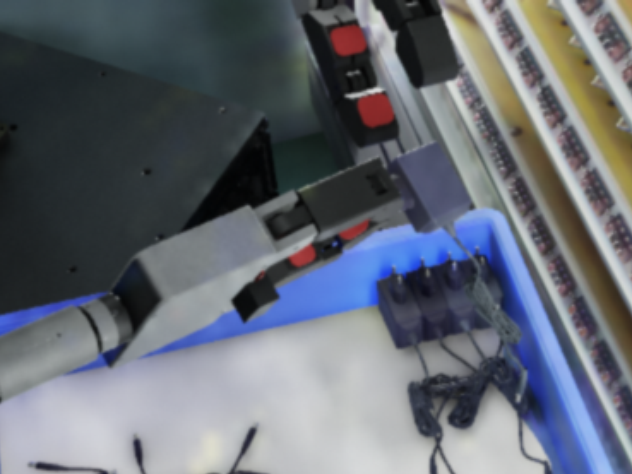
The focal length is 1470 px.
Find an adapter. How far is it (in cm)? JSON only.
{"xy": [422, 190], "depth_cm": 132.9}
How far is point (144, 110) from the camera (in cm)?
205.2
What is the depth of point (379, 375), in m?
1.670
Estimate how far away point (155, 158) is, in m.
1.995
